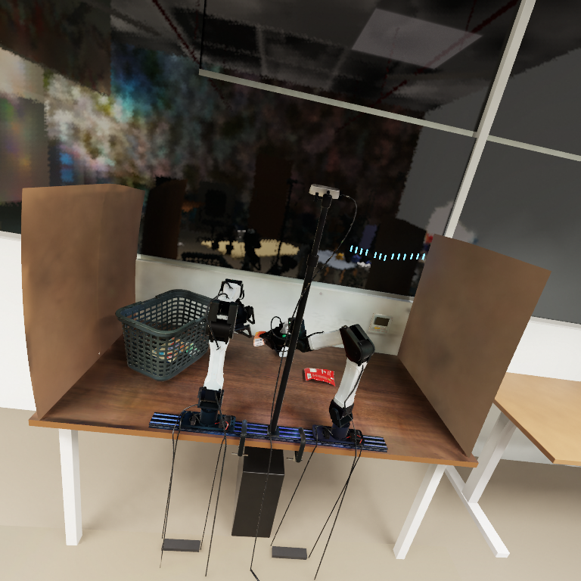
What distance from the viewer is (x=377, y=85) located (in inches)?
61.89

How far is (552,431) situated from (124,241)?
7.529ft

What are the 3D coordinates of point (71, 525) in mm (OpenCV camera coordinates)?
(-927, 994, 1357)

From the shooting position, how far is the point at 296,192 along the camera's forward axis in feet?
5.583

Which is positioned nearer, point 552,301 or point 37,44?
point 37,44

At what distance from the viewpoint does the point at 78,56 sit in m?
1.449

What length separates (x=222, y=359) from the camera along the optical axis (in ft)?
3.621

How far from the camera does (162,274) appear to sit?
69.88 inches

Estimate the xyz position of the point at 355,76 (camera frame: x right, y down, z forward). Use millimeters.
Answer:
(317, -1039, 1553)

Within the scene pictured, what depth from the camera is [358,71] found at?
60.91 inches

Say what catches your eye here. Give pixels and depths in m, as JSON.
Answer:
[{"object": "grey plastic basket", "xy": [156, 373], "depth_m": 1.340}, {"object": "red candy bag", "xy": [321, 375], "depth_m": 1.627}]

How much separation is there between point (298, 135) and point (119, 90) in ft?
2.824

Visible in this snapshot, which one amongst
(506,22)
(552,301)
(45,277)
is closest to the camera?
(45,277)

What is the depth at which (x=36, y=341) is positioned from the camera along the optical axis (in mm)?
1031

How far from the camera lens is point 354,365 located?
1.118 meters

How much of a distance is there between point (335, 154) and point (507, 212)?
103.7 centimetres

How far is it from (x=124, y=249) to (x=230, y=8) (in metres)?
1.198

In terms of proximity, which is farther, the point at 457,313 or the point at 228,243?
the point at 228,243
